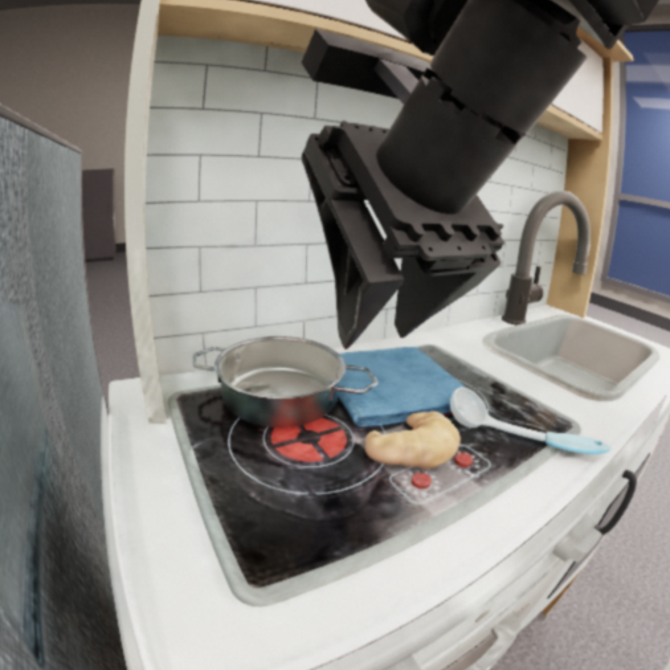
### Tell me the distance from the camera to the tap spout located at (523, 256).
47.3 cm

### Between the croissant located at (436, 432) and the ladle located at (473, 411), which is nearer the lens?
the croissant

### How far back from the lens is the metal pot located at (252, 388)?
31.2 cm

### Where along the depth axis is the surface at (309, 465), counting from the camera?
23.4 cm

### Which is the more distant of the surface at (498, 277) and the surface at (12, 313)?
the surface at (498, 277)

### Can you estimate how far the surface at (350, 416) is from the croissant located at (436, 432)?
7.4 cm

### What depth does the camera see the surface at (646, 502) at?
89.8 cm

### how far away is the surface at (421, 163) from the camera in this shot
16.2 cm

